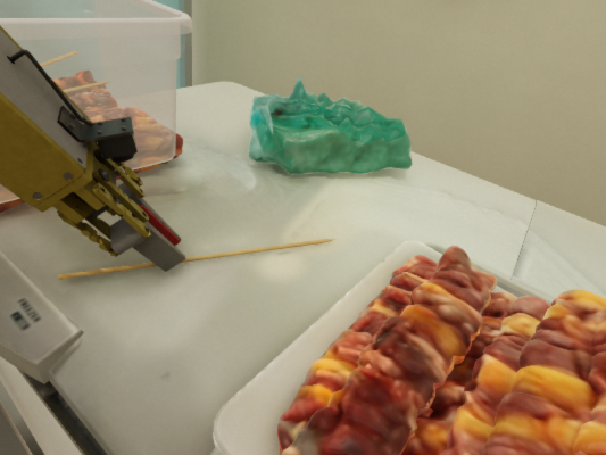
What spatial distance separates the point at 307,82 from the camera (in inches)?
43.51

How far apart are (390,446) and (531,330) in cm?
15.1

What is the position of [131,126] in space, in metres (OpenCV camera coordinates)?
(-0.123, -0.072, 0.250)

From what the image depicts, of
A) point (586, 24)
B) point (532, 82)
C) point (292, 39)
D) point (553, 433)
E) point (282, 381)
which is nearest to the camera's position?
point (553, 433)

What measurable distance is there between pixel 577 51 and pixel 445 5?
28.3cm

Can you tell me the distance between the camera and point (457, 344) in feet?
0.826

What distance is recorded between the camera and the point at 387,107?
1001 millimetres

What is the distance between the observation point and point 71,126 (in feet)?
0.752

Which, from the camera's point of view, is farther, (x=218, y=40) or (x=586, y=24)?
(x=218, y=40)

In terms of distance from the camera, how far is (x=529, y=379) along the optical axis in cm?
20.4

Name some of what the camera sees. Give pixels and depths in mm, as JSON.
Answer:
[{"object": "red meat skewer", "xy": [450, 305], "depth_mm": 275}, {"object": "green bag", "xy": [373, 146], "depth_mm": 546}]

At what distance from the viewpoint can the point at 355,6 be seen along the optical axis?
3.085 feet

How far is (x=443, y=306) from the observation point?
273mm

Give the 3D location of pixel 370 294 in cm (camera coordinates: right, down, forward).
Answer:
(5.9, 5.9, 32.5)

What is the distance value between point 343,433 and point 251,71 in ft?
3.981

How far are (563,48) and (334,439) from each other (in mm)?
894

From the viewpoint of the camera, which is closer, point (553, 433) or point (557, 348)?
point (553, 433)

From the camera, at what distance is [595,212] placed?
2.757 ft
